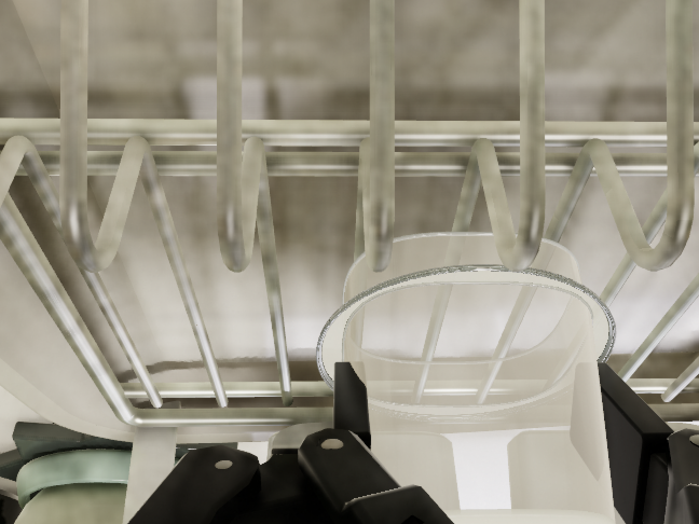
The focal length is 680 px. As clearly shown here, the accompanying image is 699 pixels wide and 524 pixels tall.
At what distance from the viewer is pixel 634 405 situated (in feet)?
0.464

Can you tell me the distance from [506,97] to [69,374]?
17.3 centimetres

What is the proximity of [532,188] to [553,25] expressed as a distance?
56mm

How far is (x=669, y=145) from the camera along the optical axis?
0.344 ft

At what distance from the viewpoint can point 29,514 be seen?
0.320 metres

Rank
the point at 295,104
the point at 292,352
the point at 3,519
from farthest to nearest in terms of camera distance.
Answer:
the point at 3,519, the point at 292,352, the point at 295,104

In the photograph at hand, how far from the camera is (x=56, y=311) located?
0.618 feet

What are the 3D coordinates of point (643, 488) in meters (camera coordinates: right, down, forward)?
(0.057, 0.044, 0.132)

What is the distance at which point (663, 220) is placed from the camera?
15.8cm

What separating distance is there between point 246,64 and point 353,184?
0.046 metres

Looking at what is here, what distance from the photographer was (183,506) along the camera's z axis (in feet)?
0.335

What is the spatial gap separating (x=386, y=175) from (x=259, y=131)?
44mm

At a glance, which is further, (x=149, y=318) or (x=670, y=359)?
(x=670, y=359)

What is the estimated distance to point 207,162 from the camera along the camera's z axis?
5.71 inches

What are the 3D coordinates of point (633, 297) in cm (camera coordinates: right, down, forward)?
(9.7, 1.2, 23.0)

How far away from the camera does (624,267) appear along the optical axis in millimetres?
176

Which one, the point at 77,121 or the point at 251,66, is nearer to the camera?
the point at 77,121

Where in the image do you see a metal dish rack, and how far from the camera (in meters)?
(1, 214), 0.154 meters

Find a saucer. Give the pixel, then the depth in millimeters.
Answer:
(109, 471), 320 millimeters
